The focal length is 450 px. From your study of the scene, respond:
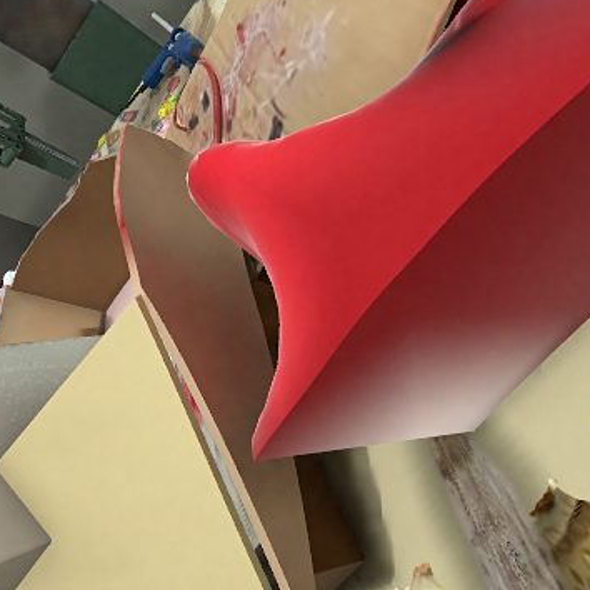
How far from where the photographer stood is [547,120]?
7.7 cm

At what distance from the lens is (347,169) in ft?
0.306

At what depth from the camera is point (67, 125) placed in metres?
2.264

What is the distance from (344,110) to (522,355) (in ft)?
0.380

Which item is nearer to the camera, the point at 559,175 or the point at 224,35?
the point at 559,175

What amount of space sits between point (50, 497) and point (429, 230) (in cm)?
14.5

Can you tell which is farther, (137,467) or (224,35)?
(224,35)

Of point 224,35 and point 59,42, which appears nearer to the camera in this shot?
point 224,35

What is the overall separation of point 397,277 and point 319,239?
2.0cm

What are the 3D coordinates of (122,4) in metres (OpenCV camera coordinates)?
(-0.811, -1.384, 2.003)

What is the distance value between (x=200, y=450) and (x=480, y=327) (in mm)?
84

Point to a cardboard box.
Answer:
(230, 545)

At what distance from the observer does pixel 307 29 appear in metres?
0.186

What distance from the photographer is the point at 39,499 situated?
0.156 m

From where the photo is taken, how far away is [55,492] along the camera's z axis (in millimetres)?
153

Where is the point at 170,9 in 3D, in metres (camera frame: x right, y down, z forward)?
(-0.611, -1.428, 2.095)

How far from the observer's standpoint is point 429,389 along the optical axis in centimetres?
13.6

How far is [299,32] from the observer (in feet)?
0.625
